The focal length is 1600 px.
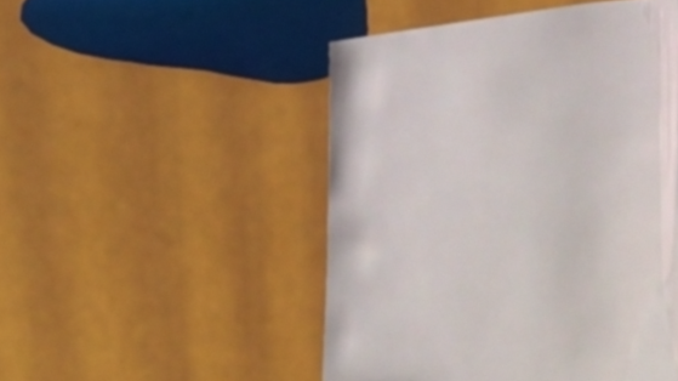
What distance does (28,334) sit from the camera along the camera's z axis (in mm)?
424

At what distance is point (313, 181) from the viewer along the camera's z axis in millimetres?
406

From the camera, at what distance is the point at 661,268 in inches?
7.39

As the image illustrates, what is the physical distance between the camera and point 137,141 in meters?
0.41

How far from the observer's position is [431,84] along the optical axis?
18.2 cm

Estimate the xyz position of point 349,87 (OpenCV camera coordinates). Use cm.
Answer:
(0.1, -1.2, 18.1)

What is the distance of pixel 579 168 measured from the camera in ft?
0.61

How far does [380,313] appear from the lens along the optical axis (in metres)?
0.18

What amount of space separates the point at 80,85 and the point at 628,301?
0.24 meters

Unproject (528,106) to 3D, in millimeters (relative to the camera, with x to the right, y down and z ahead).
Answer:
(22, -10, 184)

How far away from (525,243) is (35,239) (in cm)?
25.2

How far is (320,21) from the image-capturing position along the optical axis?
0.39 m

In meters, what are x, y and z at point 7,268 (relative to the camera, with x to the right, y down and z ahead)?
(-0.084, 0.020, 0.420)

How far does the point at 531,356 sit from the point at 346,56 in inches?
1.63

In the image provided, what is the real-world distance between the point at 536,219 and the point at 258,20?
217 mm

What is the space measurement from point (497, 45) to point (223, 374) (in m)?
0.25

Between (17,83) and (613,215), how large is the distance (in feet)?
0.82

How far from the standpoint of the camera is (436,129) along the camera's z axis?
18.3 centimetres
